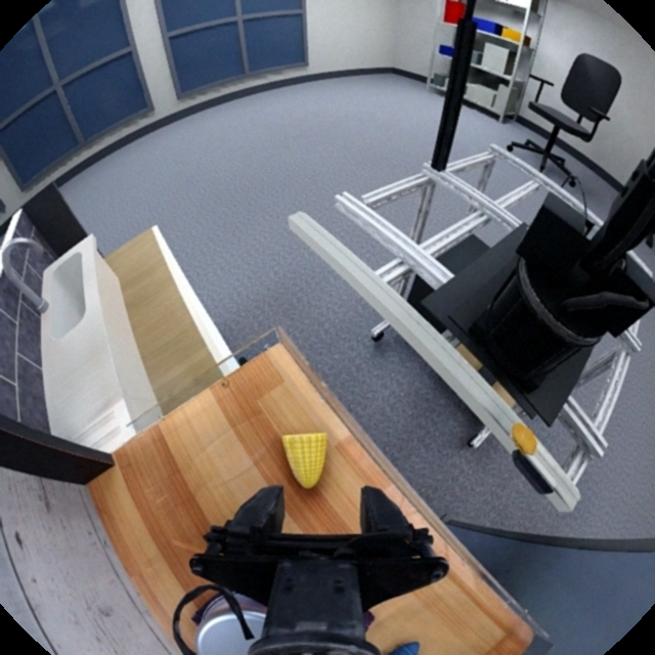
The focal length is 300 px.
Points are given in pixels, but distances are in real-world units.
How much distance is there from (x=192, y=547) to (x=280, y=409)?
0.461ft

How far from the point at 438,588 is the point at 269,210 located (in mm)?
1405

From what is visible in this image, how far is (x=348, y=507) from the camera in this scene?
0.630ft

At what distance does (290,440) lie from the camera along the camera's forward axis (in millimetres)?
191

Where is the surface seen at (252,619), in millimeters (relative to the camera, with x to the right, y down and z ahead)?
(-48, 185, 117)

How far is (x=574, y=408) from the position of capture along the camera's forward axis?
22.5cm

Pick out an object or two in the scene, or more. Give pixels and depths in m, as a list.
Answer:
- white kitchen furniture (181, 284): 0.450 m
- yellow toy food (305, 472): 0.187 m

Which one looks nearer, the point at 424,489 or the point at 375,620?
the point at 375,620

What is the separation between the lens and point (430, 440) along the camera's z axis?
771mm

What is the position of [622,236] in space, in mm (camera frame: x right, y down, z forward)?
(176, -54, 106)

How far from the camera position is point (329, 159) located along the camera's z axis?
153.9cm

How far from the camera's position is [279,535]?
106mm

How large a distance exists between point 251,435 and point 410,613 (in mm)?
197

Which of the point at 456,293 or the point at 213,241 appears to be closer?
the point at 456,293

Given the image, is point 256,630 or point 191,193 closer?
point 256,630

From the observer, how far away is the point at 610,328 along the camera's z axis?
0.146 meters

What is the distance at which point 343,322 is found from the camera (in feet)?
3.191

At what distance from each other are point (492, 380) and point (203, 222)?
135.2 cm
